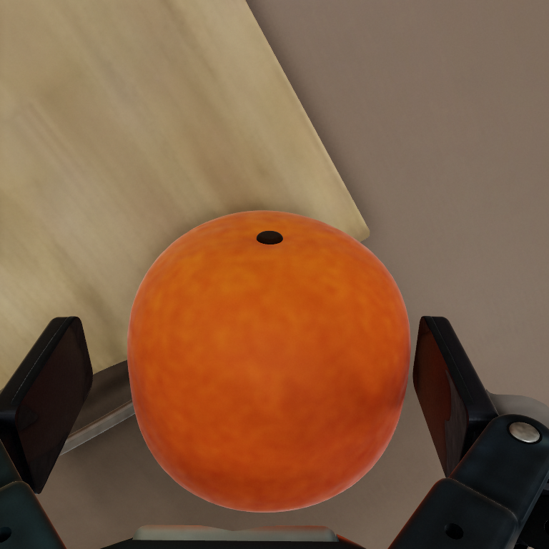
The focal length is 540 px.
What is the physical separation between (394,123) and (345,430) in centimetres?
10.6

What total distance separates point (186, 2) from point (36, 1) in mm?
37

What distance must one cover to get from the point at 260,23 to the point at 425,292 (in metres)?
0.11

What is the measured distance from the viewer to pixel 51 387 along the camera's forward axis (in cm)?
11.8

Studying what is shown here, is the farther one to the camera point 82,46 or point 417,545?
point 82,46

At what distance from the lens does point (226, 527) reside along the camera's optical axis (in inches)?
9.84

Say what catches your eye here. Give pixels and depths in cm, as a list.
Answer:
- orange (279, 362): 10.6 cm

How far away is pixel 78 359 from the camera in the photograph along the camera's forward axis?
134 mm

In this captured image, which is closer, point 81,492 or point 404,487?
point 81,492

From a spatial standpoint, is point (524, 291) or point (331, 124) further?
point (524, 291)

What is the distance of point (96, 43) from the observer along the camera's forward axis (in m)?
0.14

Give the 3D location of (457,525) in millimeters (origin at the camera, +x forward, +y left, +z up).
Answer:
(73, -25, -34)

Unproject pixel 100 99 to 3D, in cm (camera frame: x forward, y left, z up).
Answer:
(14.6, 4.7, 4.8)

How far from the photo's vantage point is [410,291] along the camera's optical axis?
0.672 feet

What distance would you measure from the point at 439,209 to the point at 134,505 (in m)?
0.18

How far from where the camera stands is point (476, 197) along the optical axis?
7.51 inches

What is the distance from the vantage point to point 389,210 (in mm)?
189

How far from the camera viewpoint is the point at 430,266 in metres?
0.20
